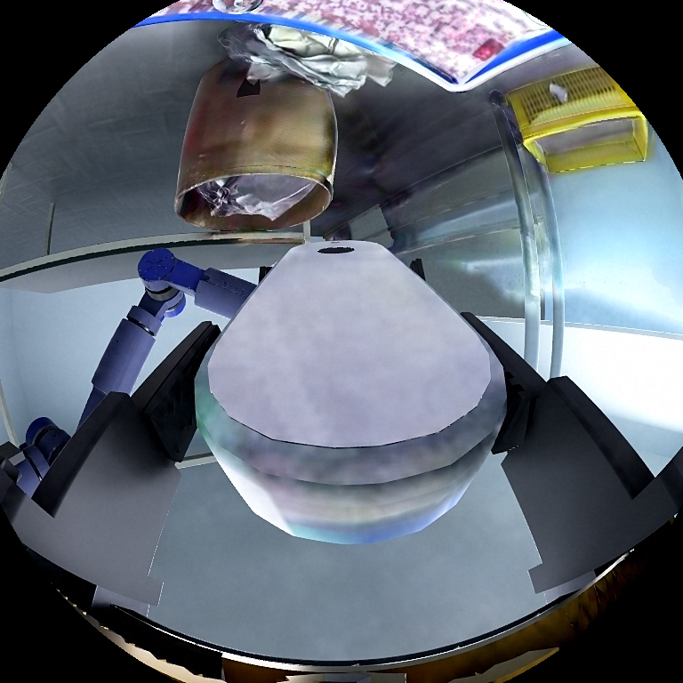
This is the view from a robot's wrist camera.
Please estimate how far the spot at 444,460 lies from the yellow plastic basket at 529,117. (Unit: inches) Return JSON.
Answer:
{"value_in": 54.5}
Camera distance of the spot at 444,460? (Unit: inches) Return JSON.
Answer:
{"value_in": 1.1}
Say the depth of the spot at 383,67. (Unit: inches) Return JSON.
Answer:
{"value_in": 19.6}
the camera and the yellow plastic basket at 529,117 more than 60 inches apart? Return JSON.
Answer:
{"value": false}
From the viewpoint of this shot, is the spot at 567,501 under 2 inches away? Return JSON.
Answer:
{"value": true}
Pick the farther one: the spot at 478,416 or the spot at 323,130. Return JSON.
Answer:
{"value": "spot at 323,130"}
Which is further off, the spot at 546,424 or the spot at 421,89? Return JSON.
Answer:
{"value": "spot at 421,89"}
